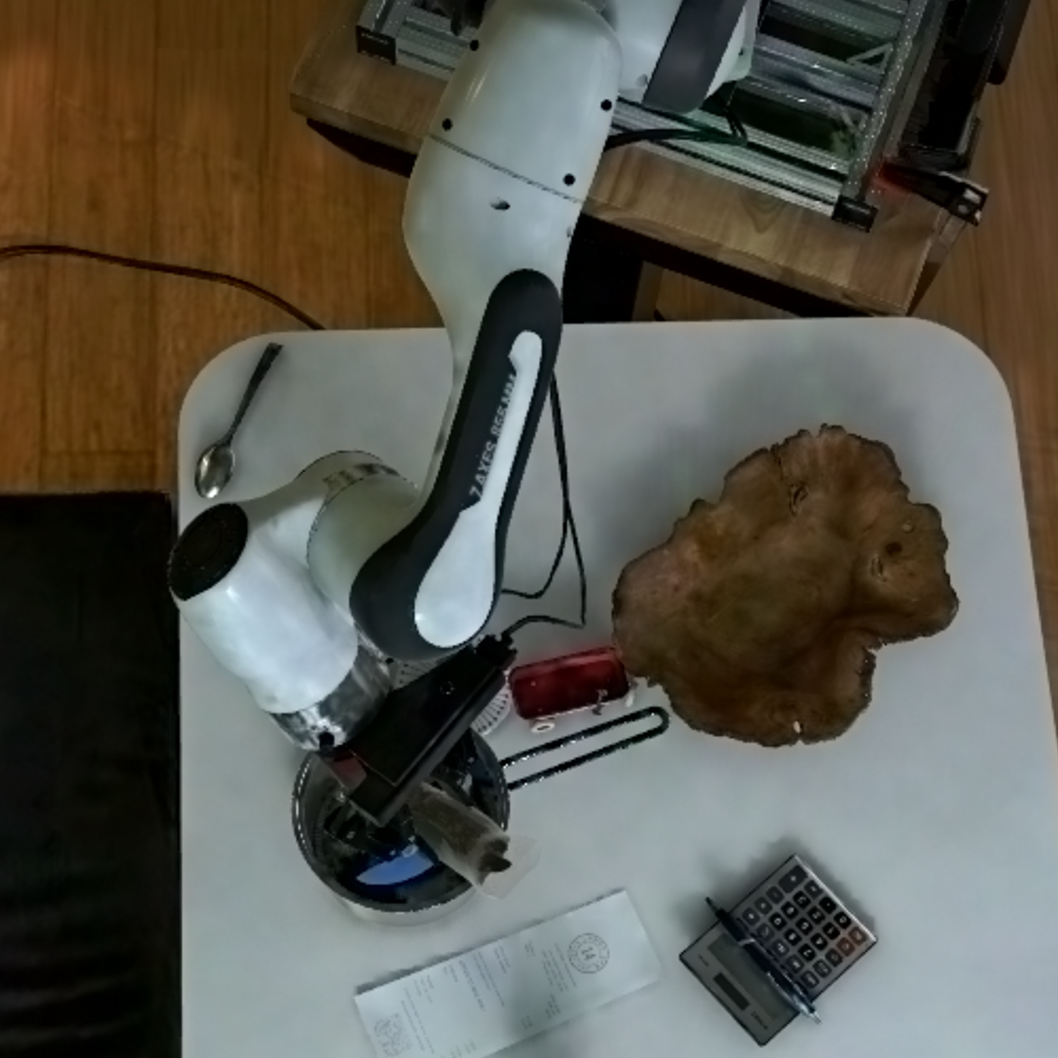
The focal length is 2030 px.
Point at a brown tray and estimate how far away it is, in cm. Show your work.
Location: (805, 618)
Opposite edges: (671, 708), (907, 487)
Size in pixels = sqrt((907 - 671)^2 + (708 - 487)^2) = 323 px
Physical size ≈ 29.3 cm
Depth = focal length * physical size / size in pixels = 2030 * 29.3 / 323 = 184.1 cm
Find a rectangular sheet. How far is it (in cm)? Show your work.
Location: (563, 987)
Opposite edges: (372, 1047), (643, 929)
Size in pixels = sqrt((643 - 372)^2 + (1047 - 929)^2) = 296 px
Physical size ≈ 24.5 cm
Depth = focal length * physical size / size in pixels = 2030 * 24.5 / 296 = 168.0 cm
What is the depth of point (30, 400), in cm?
260.4
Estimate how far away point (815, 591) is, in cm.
178.4
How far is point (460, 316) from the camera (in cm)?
127.5
